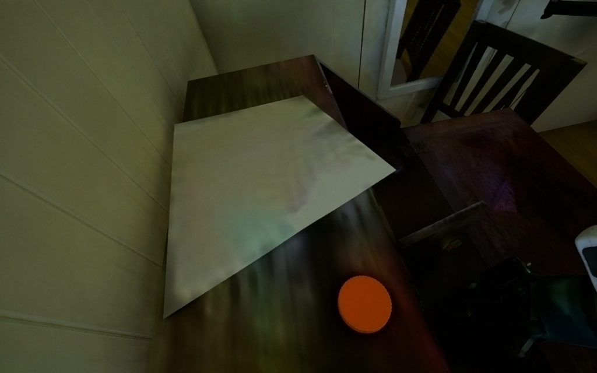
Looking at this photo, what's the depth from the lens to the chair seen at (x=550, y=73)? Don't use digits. eight hundred one millimetres
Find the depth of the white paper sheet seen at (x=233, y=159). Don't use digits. three hundred ninety-two millimetres
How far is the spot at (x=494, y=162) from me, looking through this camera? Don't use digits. six hundred forty-three millimetres
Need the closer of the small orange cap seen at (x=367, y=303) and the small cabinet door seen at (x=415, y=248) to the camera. the small orange cap
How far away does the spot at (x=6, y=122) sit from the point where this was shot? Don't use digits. one hundred eighty-eight millimetres
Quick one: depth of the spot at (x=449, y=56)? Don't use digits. one thousand ninety-six millimetres
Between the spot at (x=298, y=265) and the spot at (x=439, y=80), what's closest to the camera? the spot at (x=298, y=265)
